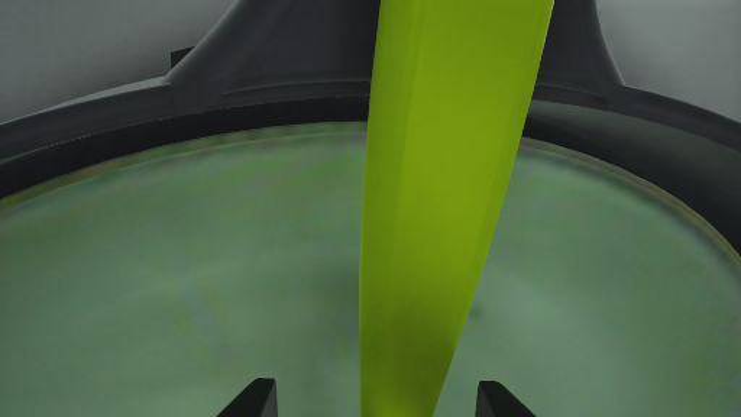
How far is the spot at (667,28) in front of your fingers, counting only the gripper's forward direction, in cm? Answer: Roughly 2.5 centimeters
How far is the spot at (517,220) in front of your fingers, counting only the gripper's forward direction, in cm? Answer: Roughly 1.1 centimeters
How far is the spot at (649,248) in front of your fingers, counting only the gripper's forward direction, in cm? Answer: Roughly 1.3 centimeters
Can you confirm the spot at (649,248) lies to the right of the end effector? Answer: Yes
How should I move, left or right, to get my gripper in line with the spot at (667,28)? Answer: Right
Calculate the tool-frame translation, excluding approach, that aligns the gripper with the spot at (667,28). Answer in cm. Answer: Right by 4.3 centimeters; up by 5.1 centimeters
